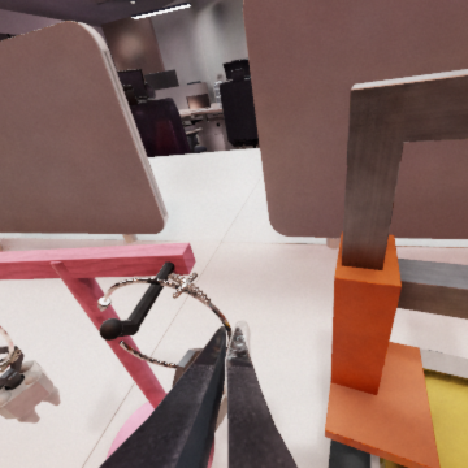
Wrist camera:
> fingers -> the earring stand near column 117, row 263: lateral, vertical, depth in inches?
About 2.2in left, 0.8in up and 0.9in forward.
